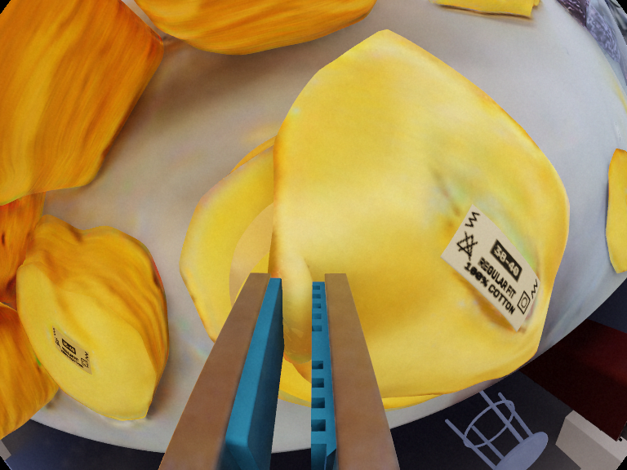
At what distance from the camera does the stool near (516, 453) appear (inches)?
21.0

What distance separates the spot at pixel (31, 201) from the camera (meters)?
0.165

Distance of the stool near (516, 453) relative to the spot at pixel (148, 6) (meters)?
1.364

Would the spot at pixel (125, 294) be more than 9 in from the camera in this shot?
nope

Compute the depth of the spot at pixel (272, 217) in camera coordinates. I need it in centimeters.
11.5

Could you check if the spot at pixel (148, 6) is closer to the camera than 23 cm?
yep

